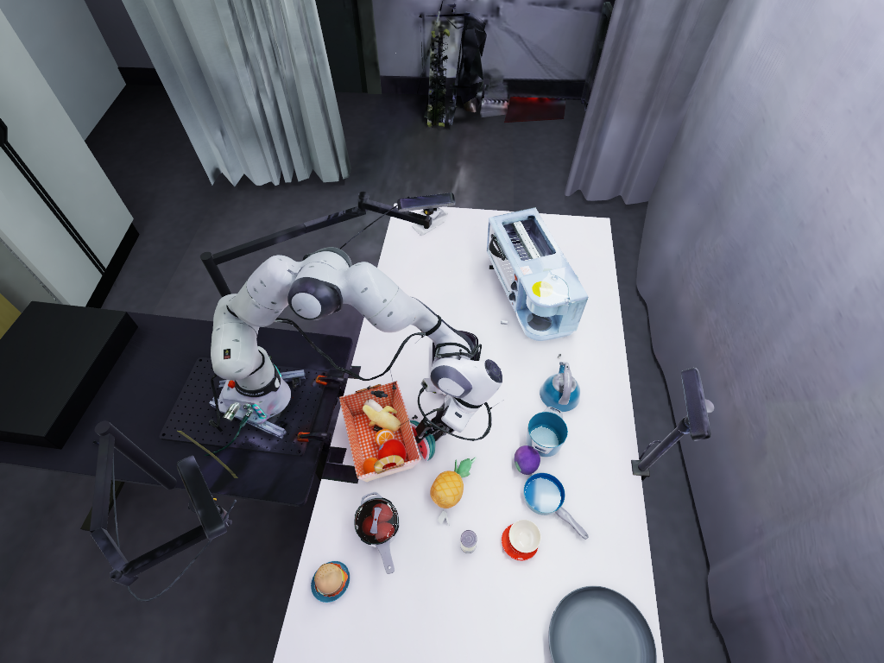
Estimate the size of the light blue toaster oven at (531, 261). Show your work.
True size ≈ 48.7 cm
Opposite edges: (509, 213), (566, 336)
Apparent size = √((566 − 509)² + (336 − 213)²) = 136 px
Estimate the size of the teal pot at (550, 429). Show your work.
True size ≈ 12.9 cm
Opposite edges: (531, 417), (563, 444)
Apparent size = √((563 − 531)² + (444 − 417)²) = 42 px
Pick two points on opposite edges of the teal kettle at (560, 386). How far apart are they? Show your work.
True size ≈ 12.0 cm
Opposite edges: (548, 377), (579, 401)
Apparent size = √((579 − 548)² + (401 − 377)²) = 39 px
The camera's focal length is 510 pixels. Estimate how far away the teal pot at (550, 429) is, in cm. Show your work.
Depth = focal length × true size ÷ apparent size = 510 × 12.9 ÷ 42 = 156.6 cm
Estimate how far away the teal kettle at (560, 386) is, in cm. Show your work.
Depth = focal length × true size ÷ apparent size = 510 × 12.0 ÷ 39 = 156.9 cm
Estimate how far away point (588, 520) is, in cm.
138.2
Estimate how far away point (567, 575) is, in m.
1.299
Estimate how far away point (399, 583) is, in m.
1.291
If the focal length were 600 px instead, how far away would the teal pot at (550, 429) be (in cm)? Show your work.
Depth = focal length × true size ÷ apparent size = 600 × 12.9 ÷ 42 = 184.3 cm
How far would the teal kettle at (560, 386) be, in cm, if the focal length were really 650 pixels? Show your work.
Depth = focal length × true size ÷ apparent size = 650 × 12.0 ÷ 39 = 200.0 cm
